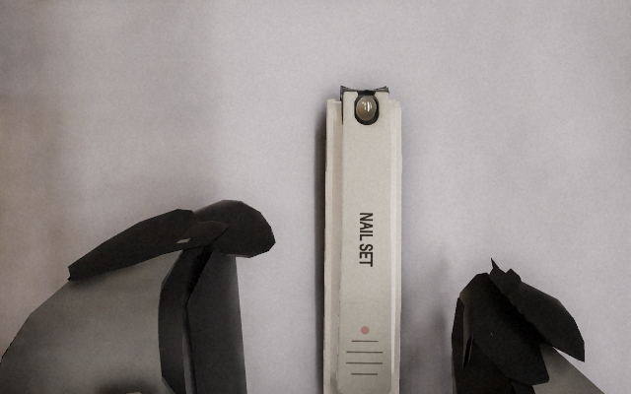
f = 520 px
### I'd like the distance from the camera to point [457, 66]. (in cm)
12.1 centimeters.

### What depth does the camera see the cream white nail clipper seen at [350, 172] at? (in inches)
4.1 inches.

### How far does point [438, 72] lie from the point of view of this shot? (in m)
0.121 meters.

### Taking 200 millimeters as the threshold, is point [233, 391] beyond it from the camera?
No.

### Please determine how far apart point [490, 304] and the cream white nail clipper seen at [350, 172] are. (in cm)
3.6 centimeters.

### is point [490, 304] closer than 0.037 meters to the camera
No.

